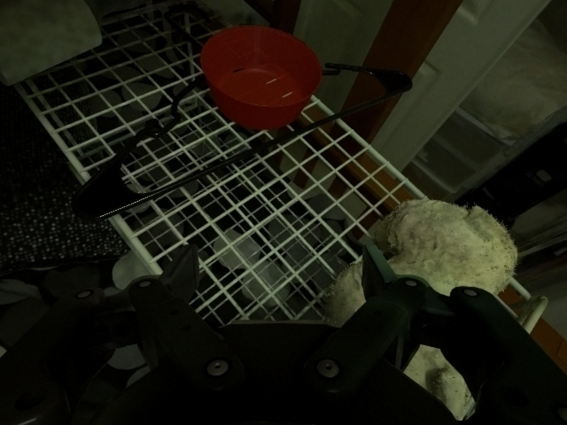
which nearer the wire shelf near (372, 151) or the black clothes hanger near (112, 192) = black clothes hanger
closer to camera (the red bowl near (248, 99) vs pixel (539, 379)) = pixel (539, 379)
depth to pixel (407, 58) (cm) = 46.9
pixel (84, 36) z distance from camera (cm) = 32.2
